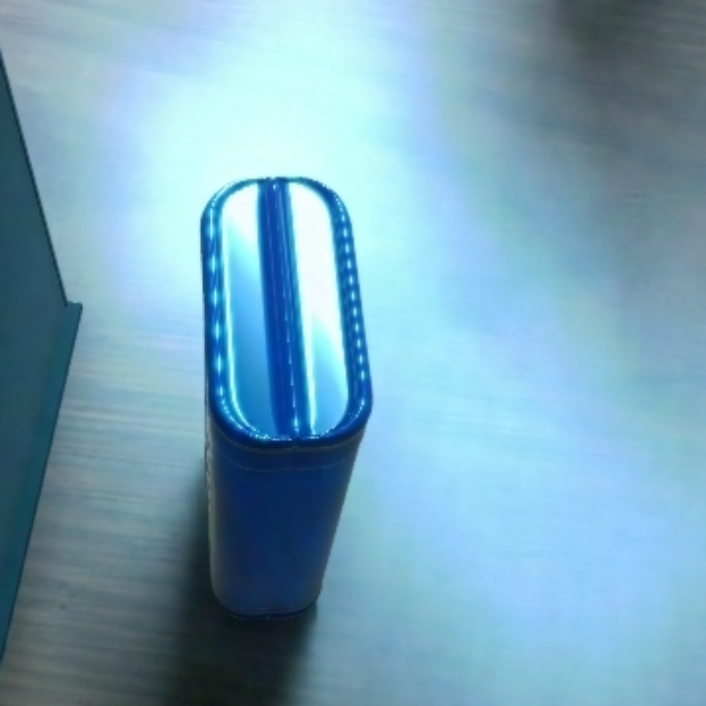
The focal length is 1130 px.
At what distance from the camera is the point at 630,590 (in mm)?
221

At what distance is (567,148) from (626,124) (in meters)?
0.018

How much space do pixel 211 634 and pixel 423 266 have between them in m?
0.095

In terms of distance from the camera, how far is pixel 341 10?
0.951 feet

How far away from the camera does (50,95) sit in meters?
0.266

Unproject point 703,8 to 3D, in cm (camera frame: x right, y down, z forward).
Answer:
(9.1, -9.0, 30.4)

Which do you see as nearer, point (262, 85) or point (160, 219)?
point (160, 219)

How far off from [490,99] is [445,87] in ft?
0.037

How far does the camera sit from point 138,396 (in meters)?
0.230

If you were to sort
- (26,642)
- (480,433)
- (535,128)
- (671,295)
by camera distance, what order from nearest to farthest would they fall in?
1. (26,642)
2. (480,433)
3. (671,295)
4. (535,128)

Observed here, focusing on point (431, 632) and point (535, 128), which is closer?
point (431, 632)

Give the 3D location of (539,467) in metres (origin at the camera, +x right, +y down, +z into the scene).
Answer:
(0.038, 0.023, 0.232)

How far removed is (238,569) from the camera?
185 millimetres

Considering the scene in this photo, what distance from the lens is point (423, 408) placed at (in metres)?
0.236

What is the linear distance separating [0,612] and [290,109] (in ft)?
0.445

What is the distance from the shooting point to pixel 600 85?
11.27 inches

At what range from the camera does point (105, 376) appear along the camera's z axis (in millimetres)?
231
